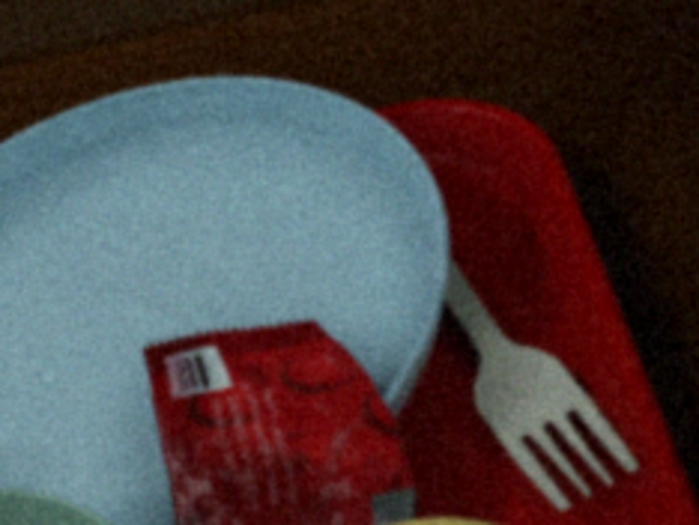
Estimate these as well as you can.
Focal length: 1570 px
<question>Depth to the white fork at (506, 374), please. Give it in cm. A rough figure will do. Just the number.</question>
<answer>41</answer>
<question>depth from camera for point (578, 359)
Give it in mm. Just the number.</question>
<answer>405</answer>
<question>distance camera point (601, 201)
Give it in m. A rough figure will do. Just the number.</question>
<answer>0.46</answer>
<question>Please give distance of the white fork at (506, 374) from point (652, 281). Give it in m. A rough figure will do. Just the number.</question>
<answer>0.05</answer>
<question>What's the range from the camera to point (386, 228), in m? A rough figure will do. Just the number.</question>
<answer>0.45</answer>
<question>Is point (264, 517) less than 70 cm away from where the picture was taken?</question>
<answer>Yes.</answer>
